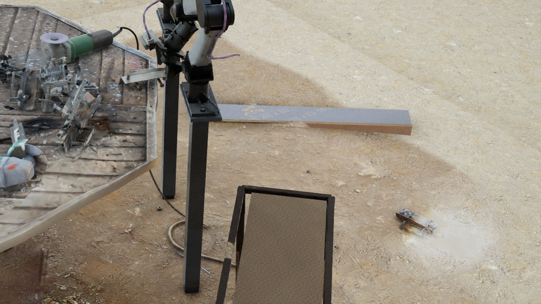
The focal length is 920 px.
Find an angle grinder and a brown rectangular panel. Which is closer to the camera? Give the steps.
Angle grinder: pixel (13, 169), depth: about 237.3 cm
Brown rectangular panel: pixel (275, 272), depth: about 268.1 cm
Depths: 237.3 < 268.1
Closer to the camera: angle grinder
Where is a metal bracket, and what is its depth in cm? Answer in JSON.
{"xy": [151, 74], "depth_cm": 297.3}
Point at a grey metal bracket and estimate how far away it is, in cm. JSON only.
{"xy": [70, 111], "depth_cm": 258.7}
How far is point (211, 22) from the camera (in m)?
2.591
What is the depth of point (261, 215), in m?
2.917
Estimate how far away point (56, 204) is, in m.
2.403
